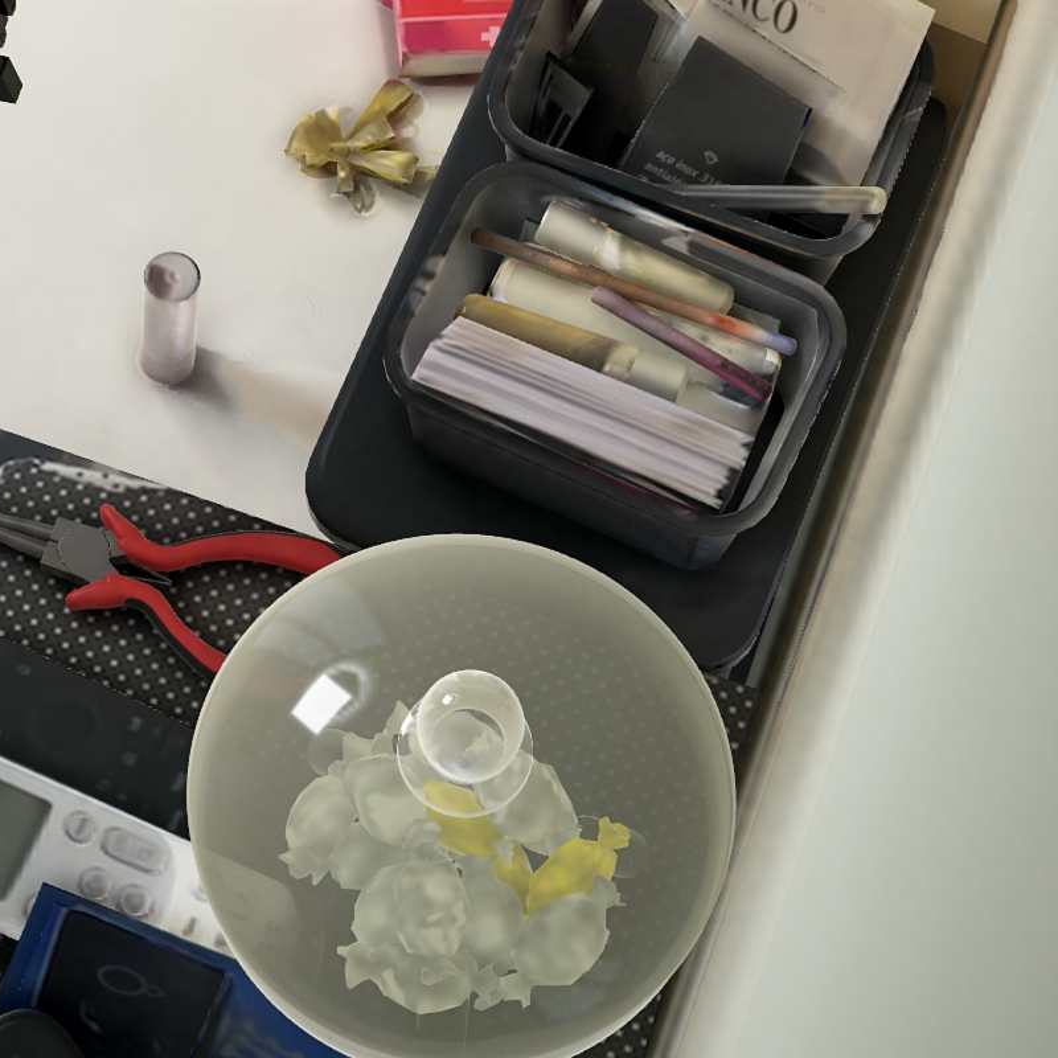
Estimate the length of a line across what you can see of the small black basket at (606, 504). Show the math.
Physical size ~ 12.8 cm
Edges: (415, 275), (801, 448)
Size in pixels = sqrt((801 - 415)**2 + (448 - 275)**2) = 423 px
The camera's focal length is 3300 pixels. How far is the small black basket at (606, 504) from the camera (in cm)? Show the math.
Depth = focal length * physical size / size in pixels = 3300 * 12.8 / 423 = 99.9 cm
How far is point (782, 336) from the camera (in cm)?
100.8
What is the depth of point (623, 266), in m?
1.02
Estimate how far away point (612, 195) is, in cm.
101.6
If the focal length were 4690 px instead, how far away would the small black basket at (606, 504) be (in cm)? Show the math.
Depth = focal length * physical size / size in pixels = 4690 * 12.8 / 423 = 141.9 cm
